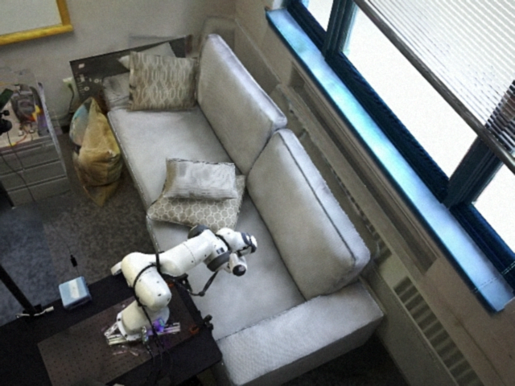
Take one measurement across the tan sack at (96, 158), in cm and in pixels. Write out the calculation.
True span: about 66.4 cm
Edge pixels: (78, 107), (110, 195)
Apparent span = sqrt((110 - 78)^2 + (195 - 107)^2) = 94 px
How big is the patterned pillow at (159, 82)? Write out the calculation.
True span: about 43.5 cm
Edge pixels: (129, 81), (195, 85)
Apparent span = sqrt((195 - 129)^2 + (85 - 81)^2) = 66 px
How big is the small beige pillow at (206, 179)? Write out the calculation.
True span: about 39.4 cm
Edge pixels: (166, 177), (235, 182)
Apparent span = sqrt((235 - 166)^2 + (182 - 177)^2) = 69 px
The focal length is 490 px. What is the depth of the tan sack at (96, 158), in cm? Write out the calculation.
Depth = focal length * true span / apparent span = 490 * 66.4 / 94 = 346.1 cm
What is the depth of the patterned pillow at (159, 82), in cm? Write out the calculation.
Depth = focal length * true span / apparent span = 490 * 43.5 / 66 = 323.0 cm
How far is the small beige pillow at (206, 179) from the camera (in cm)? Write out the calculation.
Depth = focal length * true span / apparent span = 490 * 39.4 / 69 = 279.8 cm
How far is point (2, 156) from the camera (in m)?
2.93
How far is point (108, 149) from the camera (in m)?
3.15
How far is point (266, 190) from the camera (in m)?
2.84
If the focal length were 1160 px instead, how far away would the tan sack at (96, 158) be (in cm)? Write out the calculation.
Depth = focal length * true span / apparent span = 1160 * 66.4 / 94 = 819.4 cm
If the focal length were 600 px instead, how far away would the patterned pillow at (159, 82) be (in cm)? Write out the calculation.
Depth = focal length * true span / apparent span = 600 * 43.5 / 66 = 395.5 cm
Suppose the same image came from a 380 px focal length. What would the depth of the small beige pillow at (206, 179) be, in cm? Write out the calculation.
Depth = focal length * true span / apparent span = 380 * 39.4 / 69 = 217.0 cm
